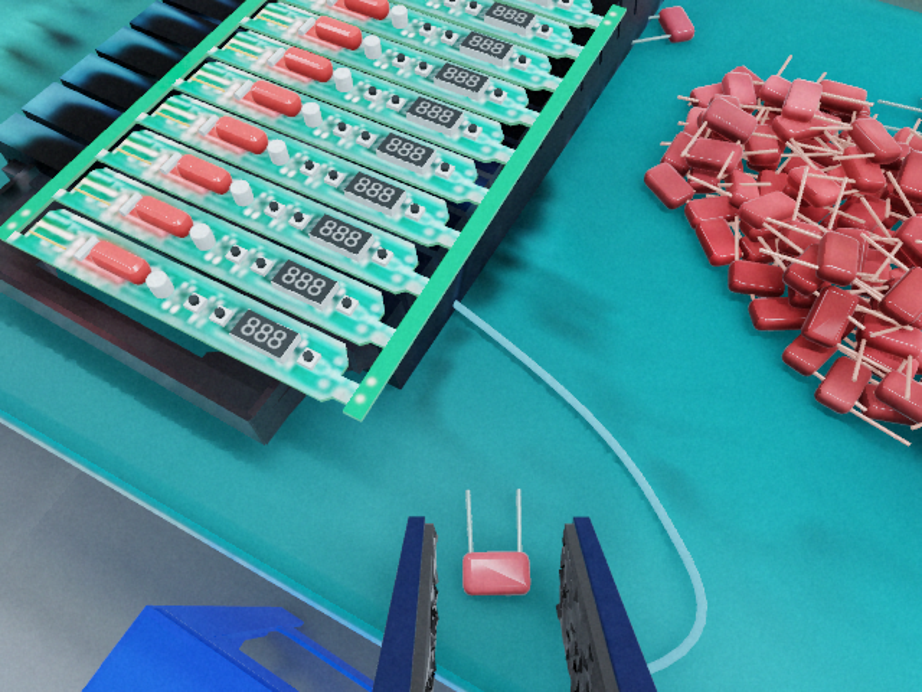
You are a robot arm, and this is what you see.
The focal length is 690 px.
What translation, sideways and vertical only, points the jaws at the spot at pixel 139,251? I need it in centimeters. Left 9.3 centimeters; up 6.3 centimeters.
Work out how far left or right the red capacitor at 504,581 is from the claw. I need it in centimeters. Right 0.2 centimeters.
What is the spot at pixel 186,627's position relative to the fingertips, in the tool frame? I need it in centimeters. Left 19.0 centimeters; down 22.9 centimeters; forward 23.4 centimeters.
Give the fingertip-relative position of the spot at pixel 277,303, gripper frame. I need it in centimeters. Left 5.5 centimeters; up 5.2 centimeters; forward 3.6 centimeters.
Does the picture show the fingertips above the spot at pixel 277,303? No.
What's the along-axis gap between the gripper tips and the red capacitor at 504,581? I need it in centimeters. 0.6 centimeters.
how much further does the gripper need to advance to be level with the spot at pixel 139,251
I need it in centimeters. 4.9 centimeters.
